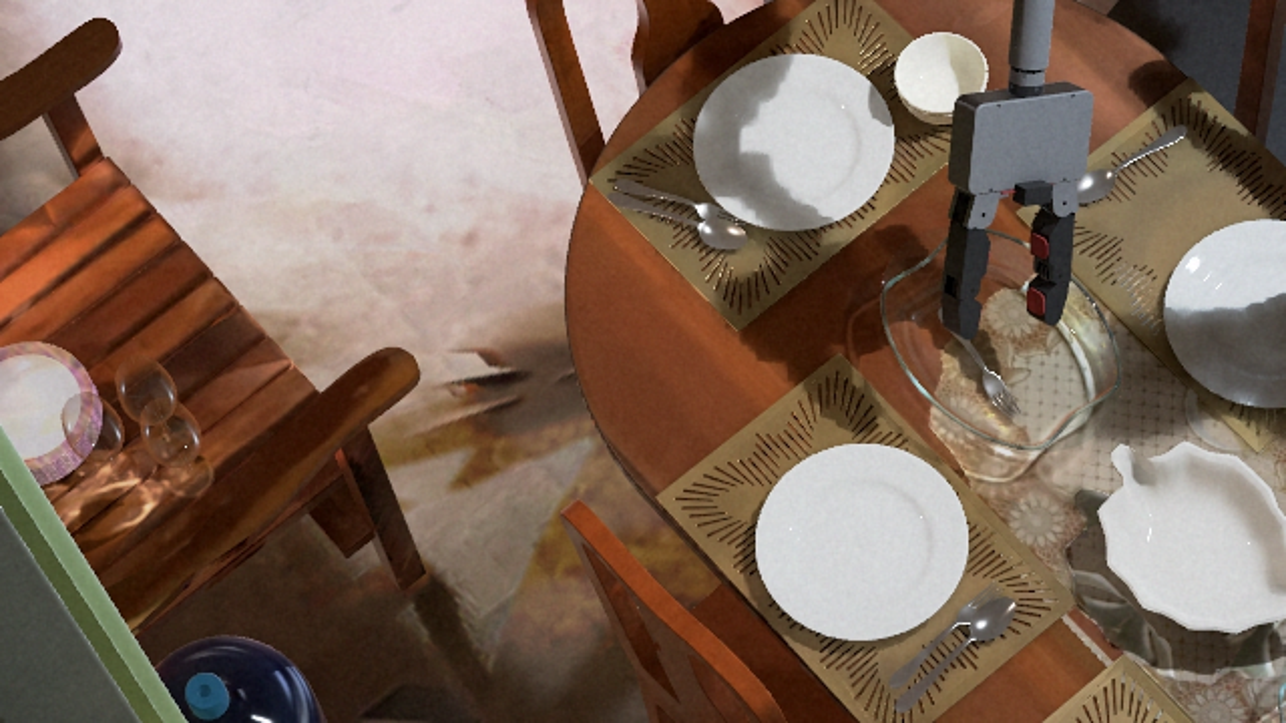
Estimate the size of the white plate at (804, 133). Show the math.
True size ≈ 26.0 cm
Edge pixels: (693, 142), (894, 142)
Size in pixels = 894 - 693 = 201 px
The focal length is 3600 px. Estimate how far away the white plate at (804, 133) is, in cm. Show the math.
Distance from the camera = focal length × true size / size in pixels = 3600 × 26.0 / 201 = 465.7 cm
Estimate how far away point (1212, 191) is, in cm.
459.1
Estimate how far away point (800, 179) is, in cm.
465.1
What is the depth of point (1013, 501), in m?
4.43
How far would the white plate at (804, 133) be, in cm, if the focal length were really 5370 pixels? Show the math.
Distance from the camera = focal length × true size / size in pixels = 5370 × 26.0 / 201 = 694.6 cm
